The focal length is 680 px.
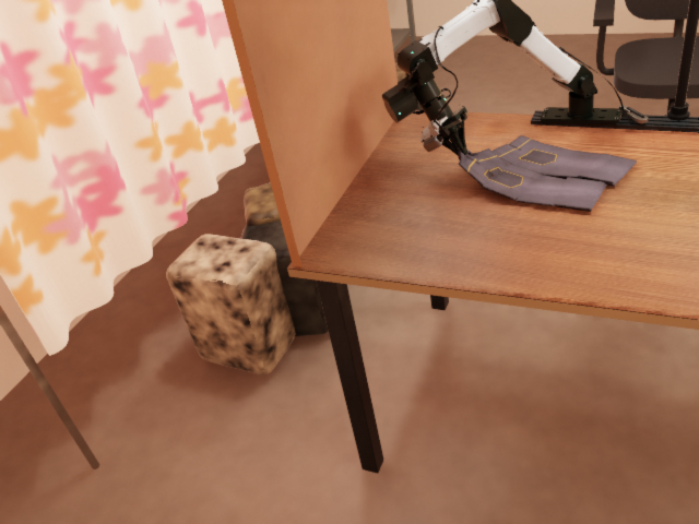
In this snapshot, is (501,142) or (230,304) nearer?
(501,142)

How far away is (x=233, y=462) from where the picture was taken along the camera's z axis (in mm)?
2027

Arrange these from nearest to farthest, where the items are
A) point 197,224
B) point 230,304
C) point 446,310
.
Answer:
point 230,304 → point 446,310 → point 197,224

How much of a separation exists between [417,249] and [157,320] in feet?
4.822

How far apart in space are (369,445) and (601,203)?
87.4 cm

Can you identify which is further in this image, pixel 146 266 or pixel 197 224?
pixel 197 224

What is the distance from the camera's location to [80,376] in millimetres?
2440

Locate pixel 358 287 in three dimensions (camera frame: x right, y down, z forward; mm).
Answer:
(35, 98, 2583)

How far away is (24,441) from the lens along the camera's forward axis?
223.0 centimetres

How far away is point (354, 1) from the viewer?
5.410ft

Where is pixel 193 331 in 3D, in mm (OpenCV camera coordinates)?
(-521, 232, 2271)

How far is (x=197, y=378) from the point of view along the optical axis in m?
2.335

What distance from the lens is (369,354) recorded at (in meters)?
2.293

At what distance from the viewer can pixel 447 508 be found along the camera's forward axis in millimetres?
1796

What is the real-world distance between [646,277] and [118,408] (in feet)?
5.671

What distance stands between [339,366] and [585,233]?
66.0 centimetres

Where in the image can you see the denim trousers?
(523,176)

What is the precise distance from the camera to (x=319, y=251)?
1533 millimetres
